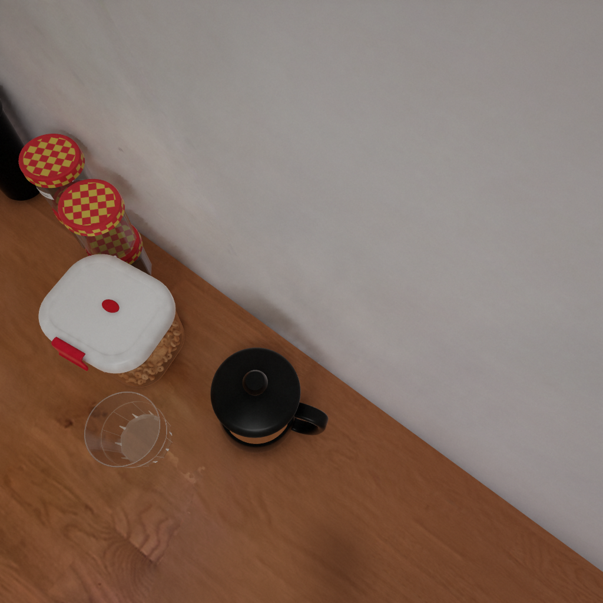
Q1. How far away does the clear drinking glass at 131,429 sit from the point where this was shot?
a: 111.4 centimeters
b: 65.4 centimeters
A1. b

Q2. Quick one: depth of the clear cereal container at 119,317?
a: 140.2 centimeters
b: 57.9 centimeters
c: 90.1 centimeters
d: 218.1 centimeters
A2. b

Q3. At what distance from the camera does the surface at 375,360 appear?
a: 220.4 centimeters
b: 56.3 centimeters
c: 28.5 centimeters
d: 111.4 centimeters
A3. b

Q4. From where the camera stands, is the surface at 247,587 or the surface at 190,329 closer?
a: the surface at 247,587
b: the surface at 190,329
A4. a

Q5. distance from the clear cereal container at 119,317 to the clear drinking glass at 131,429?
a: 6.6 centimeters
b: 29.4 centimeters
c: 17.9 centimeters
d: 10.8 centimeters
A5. c

